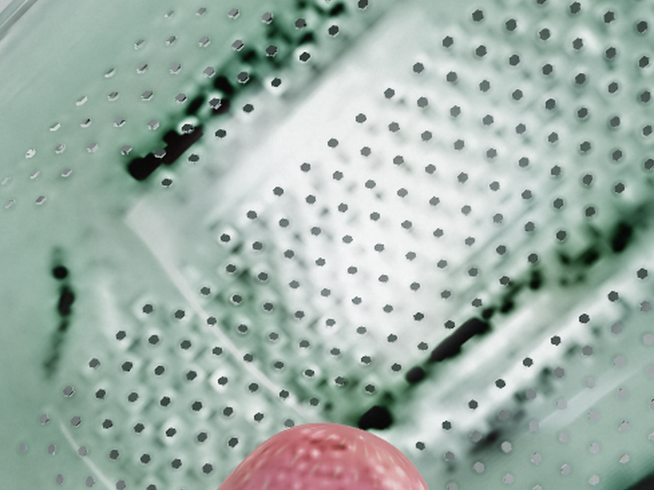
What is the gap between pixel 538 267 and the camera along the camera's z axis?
0.854 feet

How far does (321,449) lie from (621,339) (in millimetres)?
118

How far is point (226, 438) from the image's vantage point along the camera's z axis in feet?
0.886

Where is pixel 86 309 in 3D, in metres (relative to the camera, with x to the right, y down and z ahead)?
(-0.060, 0.016, 0.256)

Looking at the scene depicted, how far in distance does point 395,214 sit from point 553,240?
0.133ft

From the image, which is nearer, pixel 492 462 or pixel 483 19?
pixel 483 19

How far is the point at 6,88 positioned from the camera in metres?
0.188

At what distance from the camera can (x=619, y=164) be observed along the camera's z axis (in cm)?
25.3

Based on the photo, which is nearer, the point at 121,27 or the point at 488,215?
the point at 121,27

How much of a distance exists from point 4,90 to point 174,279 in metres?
0.085

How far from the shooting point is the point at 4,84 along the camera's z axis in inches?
7.25

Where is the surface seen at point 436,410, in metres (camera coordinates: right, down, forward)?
(0.029, 0.044, 0.270)

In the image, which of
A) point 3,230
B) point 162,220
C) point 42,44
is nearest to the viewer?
point 42,44

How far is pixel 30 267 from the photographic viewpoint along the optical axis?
245 millimetres

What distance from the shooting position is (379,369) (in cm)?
26.9

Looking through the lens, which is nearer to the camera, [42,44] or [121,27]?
[42,44]

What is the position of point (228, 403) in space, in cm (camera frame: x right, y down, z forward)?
(-2.6, 4.2, 27.0)

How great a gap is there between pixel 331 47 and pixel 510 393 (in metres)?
0.100

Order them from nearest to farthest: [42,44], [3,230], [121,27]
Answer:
1. [42,44]
2. [121,27]
3. [3,230]

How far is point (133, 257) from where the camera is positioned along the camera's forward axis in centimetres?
25.8

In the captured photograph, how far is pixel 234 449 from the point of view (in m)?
0.271

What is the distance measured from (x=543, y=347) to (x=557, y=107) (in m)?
0.061

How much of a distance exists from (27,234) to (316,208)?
7.0 centimetres
